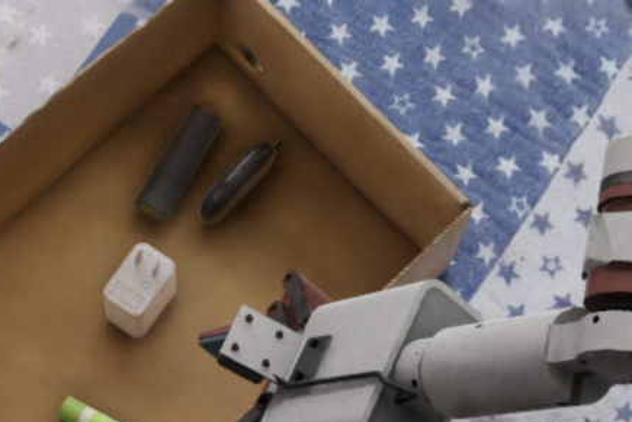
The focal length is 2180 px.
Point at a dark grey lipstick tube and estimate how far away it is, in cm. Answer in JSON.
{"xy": [204, 130], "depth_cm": 130.5}
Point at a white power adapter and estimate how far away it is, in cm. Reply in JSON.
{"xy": [127, 300], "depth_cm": 125.1}
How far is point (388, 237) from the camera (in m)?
1.307
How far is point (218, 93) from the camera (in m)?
1.334
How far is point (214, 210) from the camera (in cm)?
128.6
